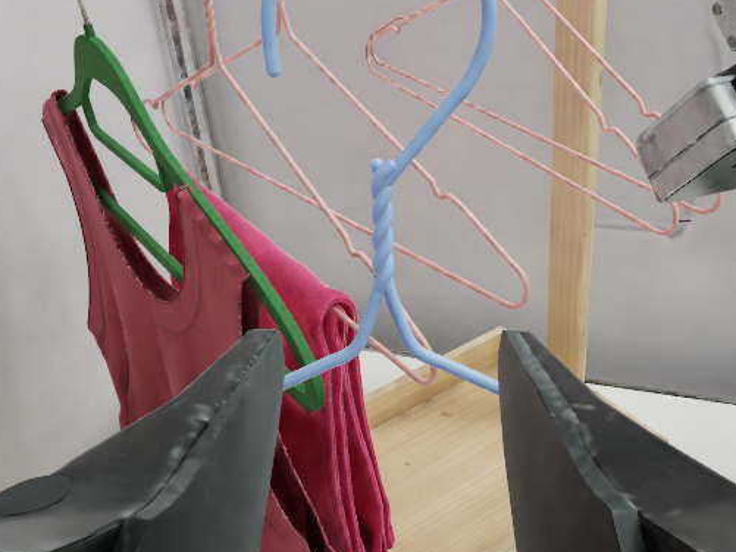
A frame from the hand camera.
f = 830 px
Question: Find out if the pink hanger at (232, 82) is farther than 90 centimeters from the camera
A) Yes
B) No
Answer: B)

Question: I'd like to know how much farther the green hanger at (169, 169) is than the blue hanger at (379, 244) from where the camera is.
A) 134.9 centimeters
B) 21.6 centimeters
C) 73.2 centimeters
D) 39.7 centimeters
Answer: B)

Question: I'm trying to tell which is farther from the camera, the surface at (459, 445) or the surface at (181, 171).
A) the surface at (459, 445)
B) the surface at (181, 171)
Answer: A)

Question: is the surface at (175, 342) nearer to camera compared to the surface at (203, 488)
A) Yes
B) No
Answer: B)

